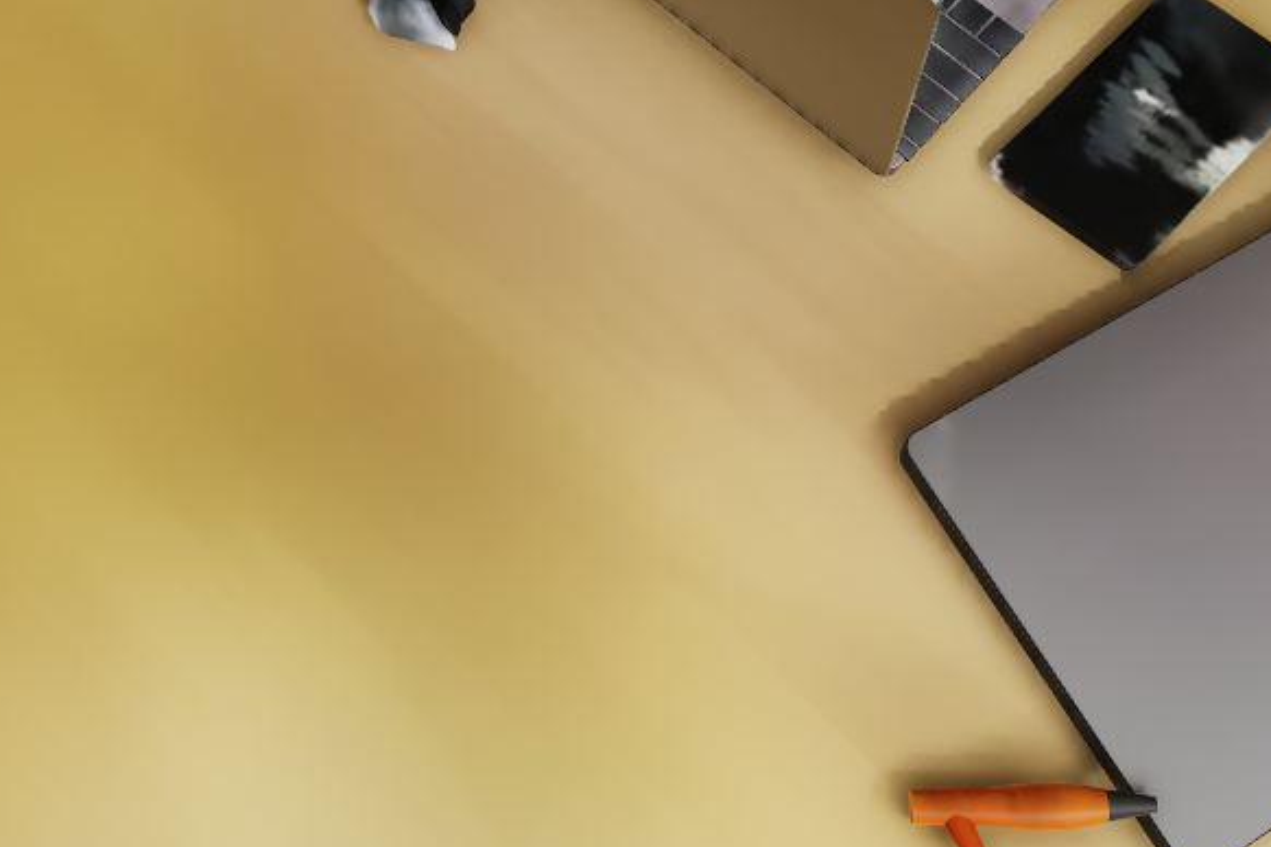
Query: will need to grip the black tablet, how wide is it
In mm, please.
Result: 95mm.
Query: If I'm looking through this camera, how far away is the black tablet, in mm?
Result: 1015mm.
